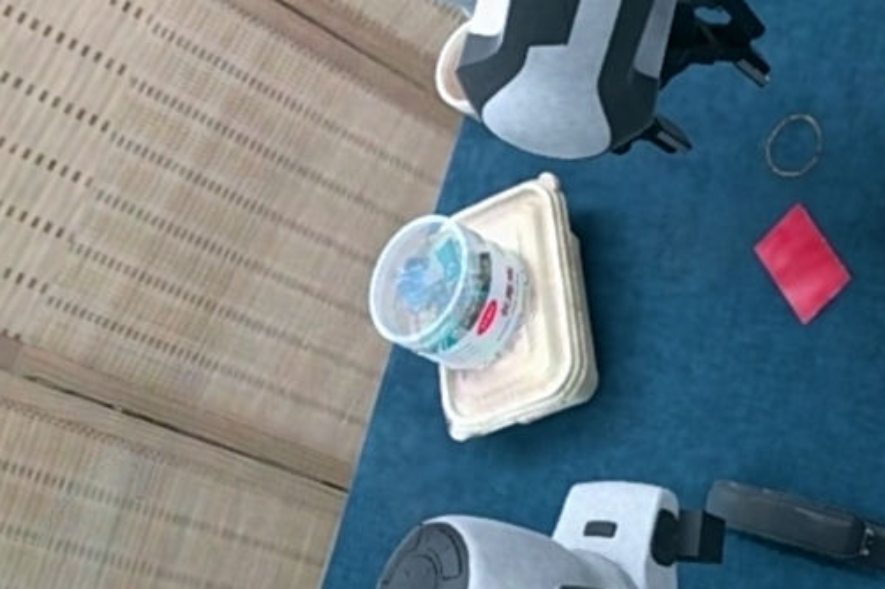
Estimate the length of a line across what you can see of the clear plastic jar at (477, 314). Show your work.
Actual size ≈ 9.7 cm
Edge pixels: (451, 368), (509, 249)
Size in pixels = √((509 − 451)² + (368 − 249)²) = 132 px
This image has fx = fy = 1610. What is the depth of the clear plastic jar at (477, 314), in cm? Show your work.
Depth = focal length × actual size ÷ size in pixels = 1610 × 9.7 ÷ 132 = 118.3 cm
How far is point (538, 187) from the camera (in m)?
1.234
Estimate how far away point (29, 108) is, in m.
1.648
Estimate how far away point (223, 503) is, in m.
1.912
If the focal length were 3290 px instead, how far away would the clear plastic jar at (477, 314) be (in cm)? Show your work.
Depth = focal length × actual size ÷ size in pixels = 3290 × 9.7 ÷ 132 = 241.8 cm
